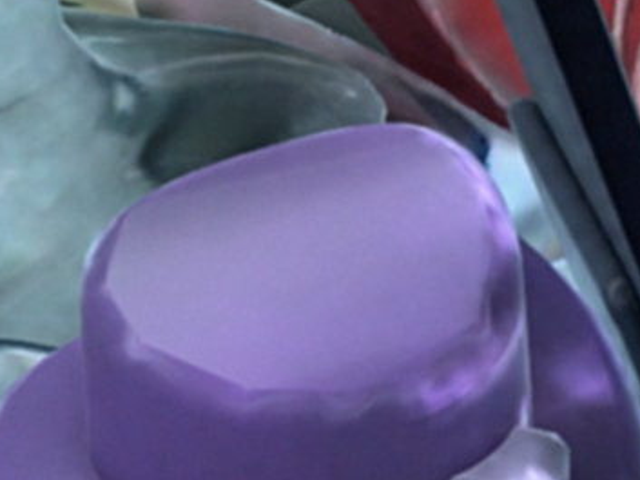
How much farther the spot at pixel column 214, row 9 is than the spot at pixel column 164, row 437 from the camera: five hundred fifty-seven millimetres.
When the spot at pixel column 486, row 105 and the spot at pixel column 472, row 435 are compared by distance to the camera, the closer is the spot at pixel column 472, row 435.
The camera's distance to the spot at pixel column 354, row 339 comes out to three hundred thirty millimetres.
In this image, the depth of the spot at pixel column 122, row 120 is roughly seven hundred ninety-eight millimetres.
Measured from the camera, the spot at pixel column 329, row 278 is three hundred thirty-six millimetres away.
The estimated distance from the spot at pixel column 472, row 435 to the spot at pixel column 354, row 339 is fifteen millimetres.
